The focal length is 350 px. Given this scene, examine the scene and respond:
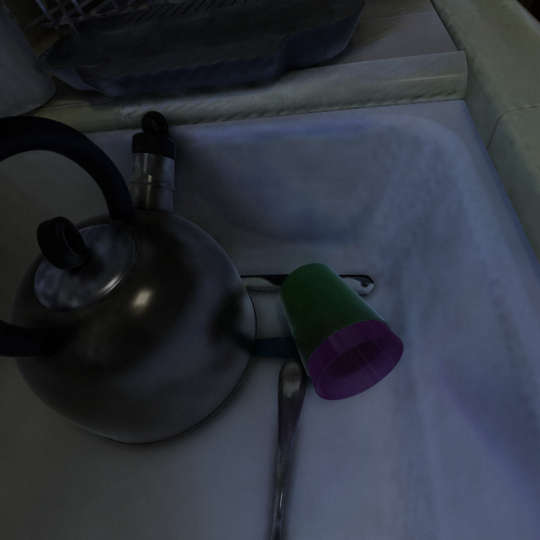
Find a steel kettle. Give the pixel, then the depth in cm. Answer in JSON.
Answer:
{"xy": [150, 375], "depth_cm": 23.4}

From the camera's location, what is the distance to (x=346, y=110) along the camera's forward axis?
0.293 m

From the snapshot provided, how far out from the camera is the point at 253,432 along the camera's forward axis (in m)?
0.297

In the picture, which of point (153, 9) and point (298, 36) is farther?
point (153, 9)

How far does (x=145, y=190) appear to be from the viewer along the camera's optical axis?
293 millimetres

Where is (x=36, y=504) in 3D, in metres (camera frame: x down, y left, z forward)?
(0.190, 0.189, 0.288)

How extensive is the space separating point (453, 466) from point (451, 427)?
0.021 m

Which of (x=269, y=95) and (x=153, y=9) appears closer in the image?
(x=269, y=95)

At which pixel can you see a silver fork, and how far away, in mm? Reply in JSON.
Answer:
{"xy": [295, 385], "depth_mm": 313}

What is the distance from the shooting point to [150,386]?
0.777ft

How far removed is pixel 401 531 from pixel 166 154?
1.087 ft

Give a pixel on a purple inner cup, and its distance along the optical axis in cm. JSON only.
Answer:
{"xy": [348, 354], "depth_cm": 32.2}

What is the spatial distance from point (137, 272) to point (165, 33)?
276 mm

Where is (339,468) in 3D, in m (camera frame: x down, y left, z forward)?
(0.152, -0.053, 0.272)

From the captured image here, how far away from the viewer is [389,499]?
25.6 cm

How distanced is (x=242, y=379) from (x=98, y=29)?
0.432 m

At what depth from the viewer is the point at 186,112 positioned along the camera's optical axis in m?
0.313

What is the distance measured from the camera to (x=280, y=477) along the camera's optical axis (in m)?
0.265

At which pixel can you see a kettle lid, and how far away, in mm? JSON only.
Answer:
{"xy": [90, 252], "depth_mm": 242}

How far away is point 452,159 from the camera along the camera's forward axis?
24.3 cm

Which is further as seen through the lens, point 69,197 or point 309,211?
point 69,197
